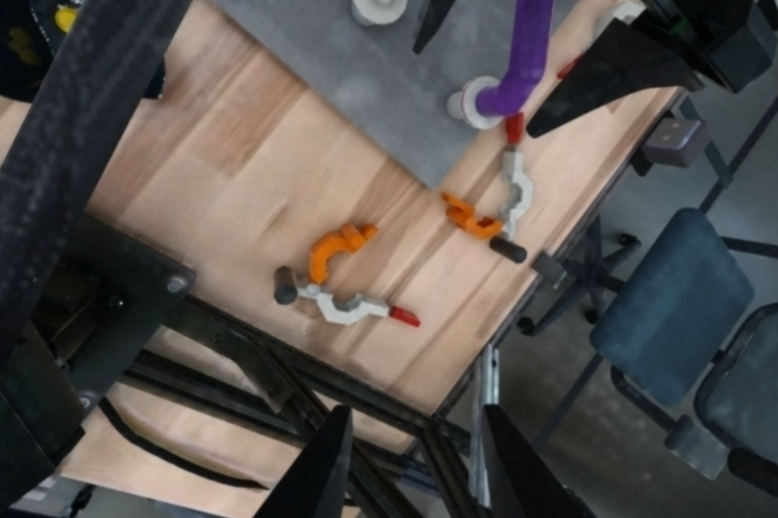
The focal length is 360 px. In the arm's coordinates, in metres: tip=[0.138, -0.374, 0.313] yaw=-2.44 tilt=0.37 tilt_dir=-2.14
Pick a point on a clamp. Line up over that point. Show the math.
Clamp: pixel (350, 312)
Where the gripper would land: (314, 215)
Gap right in the picture ~ 0.024 m
Gap up in the picture ~ -0.087 m
Picture right, in the arm's axes = (cos(yaw), sin(yaw)) = (cos(-2.44), sin(-2.44)) = (-0.764, -0.645)
Picture up, in the arm's axes = (-sin(yaw), cos(yaw)) = (0.645, -0.764)
Move = gap right * picture right + gap up * picture up = 0.024 * (-0.764, -0.645) + (-0.087) * (0.645, -0.764) = (-0.074, 0.051) m
Goal = tip + move = (0.138, -0.374) + (-0.074, 0.051) = (0.064, -0.323) m
Distance to move = sqrt((-0.074)**2 + 0.051**2) = 0.090 m
Lined up before the move (within 0.02 m)? 0.090 >= 0.02, so no
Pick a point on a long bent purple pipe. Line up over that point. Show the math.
Long bent purple pipe: pixel (496, 97)
Where the gripper would land: (314, 215)
Gap right in the picture ~ 0.120 m
Gap up in the picture ~ 0.097 m
Picture right, in the arm's axes = (cos(yaw), sin(yaw)) = (cos(-2.44), sin(-2.44)) = (-0.764, -0.645)
Picture up, in the arm's axes = (-sin(yaw), cos(yaw)) = (0.645, -0.764)
Move = gap right * picture right + gap up * picture up = 0.120 * (-0.764, -0.645) + 0.097 * (0.645, -0.764) = (-0.029, -0.152) m
Goal = tip + move = (0.138, -0.374) + (-0.029, -0.152) = (0.109, -0.526) m
Distance to move = sqrt((-0.029)**2 + (-0.152)**2) = 0.155 m
Lined up before the move (within 0.02 m)? 0.155 >= 0.02, so no
